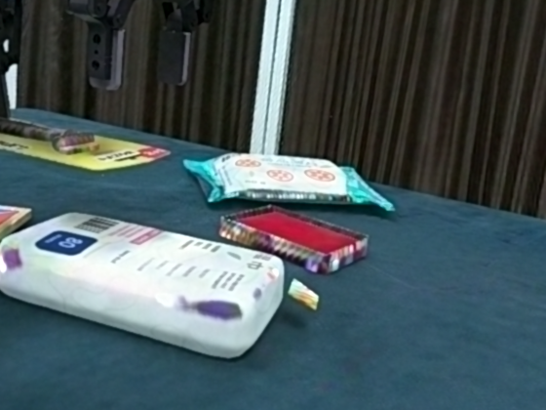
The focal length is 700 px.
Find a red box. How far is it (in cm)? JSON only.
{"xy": [315, 254], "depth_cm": 58.4}
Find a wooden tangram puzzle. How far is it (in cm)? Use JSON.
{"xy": [15, 220], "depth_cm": 61.4}
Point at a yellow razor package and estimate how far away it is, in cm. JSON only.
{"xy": [83, 153], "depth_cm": 50.4}
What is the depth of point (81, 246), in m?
0.470
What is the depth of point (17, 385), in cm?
37.3
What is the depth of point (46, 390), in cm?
37.0
